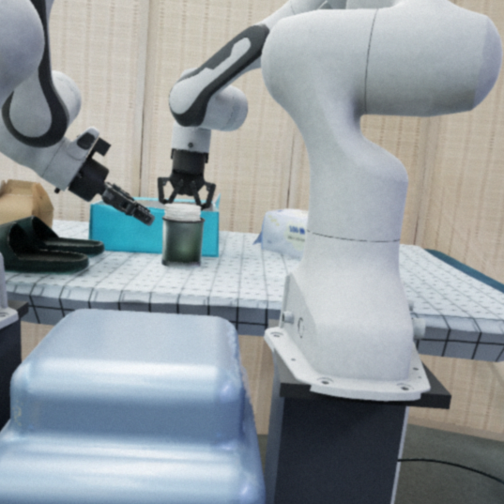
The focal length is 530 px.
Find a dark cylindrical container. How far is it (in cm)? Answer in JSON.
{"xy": [188, 251], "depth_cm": 103.3}
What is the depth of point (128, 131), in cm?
158.4
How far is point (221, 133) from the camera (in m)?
1.626
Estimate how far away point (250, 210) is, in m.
1.695
